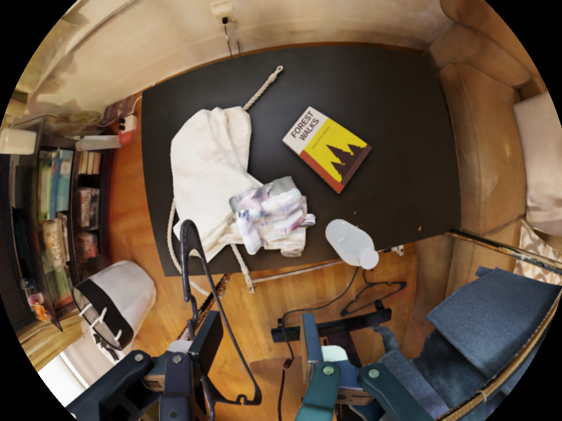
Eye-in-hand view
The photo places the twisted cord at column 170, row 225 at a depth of 45.8 centimetres.
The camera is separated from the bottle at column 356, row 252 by 27.9 centimetres.
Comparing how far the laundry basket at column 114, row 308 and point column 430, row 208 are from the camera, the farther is the laundry basket at column 114, row 308.
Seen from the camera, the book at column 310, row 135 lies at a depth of 42.0 centimetres.
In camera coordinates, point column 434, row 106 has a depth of 41.0 centimetres.
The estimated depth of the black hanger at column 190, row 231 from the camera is 25.2 centimetres.
